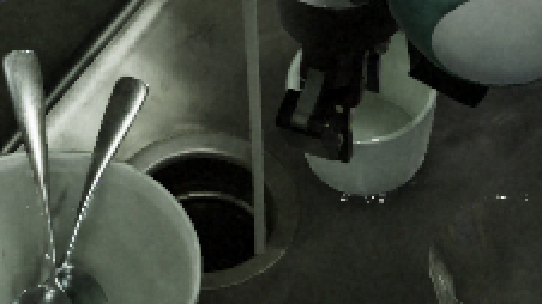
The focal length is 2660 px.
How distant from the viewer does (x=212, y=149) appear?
5.349 feet

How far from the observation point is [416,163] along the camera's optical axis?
159.4 centimetres

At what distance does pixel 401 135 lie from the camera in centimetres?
154.5

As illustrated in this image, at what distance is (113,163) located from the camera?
1535 mm

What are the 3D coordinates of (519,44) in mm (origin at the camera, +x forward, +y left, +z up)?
(1201, -112, 49)

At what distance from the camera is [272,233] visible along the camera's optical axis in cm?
159.4

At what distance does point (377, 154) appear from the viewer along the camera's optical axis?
5.099ft

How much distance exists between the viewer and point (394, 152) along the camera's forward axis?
1558 millimetres

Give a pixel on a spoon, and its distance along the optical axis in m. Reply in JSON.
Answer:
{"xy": [128, 87], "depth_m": 1.542}

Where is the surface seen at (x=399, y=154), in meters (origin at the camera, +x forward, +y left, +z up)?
(1.563, -0.075, -0.001)

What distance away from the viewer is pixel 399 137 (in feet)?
5.072
